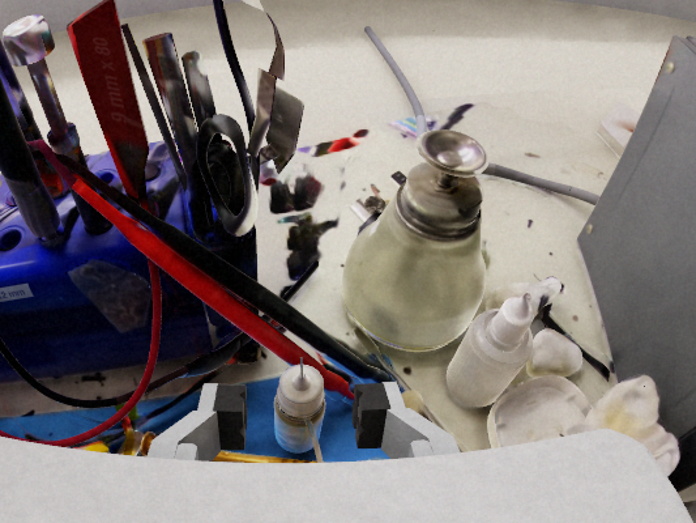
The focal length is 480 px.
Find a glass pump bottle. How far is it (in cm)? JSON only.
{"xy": [435, 305], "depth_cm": 23.0}
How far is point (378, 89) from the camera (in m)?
0.460
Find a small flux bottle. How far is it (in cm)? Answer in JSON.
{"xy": [287, 432], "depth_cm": 19.4}
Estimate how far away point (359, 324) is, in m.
0.262
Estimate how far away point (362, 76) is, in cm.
47.8
